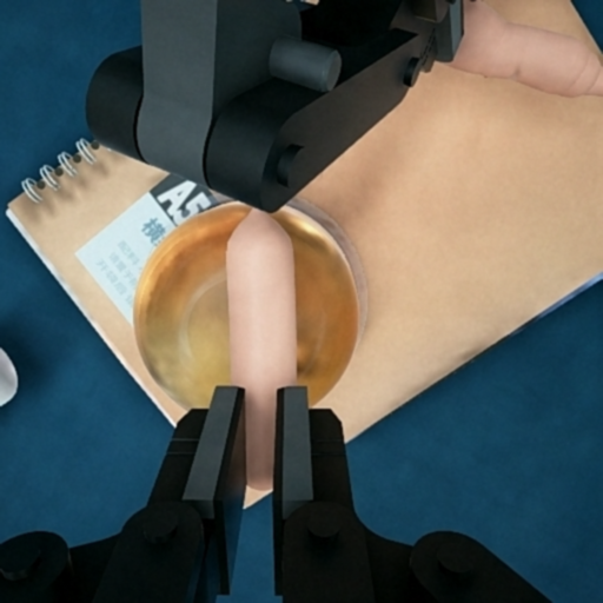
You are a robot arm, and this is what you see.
- the spot at pixel 449,181 depth estimate: 0.202 metres.
- the spot at pixel 140,257 z distance from camera: 0.206 metres.
- the spot at pixel 84,419 z-depth: 0.225 metres.
- the spot at pixel 494,530 distance from lens: 0.235 metres.
- camera distance difference the spot at pixel 284,373 vs the spot at pixel 164,478: 0.020 metres.
- sensor-to-spot at pixel 587,144 distance: 0.199 metres.
